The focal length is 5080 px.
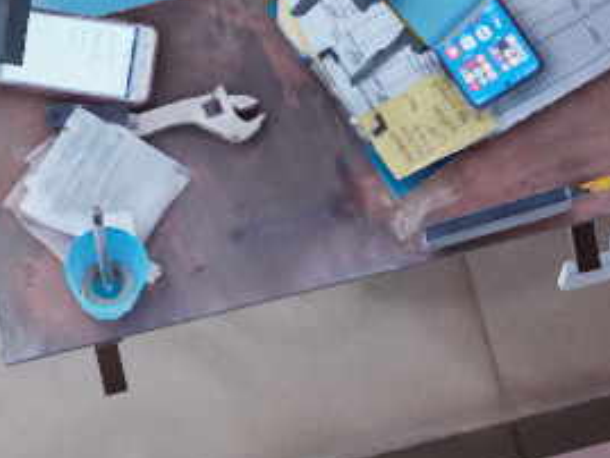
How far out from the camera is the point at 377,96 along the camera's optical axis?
15.091 feet

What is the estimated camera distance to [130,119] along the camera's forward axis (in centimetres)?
458.9

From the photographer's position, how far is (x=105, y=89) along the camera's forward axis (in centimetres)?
459.0

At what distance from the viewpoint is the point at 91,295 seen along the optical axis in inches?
178.12

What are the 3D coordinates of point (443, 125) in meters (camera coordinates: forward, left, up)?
(4.587, -0.125, 0.093)

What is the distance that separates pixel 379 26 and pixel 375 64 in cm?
23.5

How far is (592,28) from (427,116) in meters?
0.171

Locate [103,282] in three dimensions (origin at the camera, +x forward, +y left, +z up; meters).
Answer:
(4.533, 0.180, -0.048)

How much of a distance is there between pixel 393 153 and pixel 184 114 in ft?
0.629

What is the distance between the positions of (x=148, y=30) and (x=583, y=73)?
397mm

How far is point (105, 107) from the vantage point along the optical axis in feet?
15.057

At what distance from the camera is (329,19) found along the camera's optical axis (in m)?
4.615

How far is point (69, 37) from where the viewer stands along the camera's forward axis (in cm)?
460.0

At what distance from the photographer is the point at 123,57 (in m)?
4.598
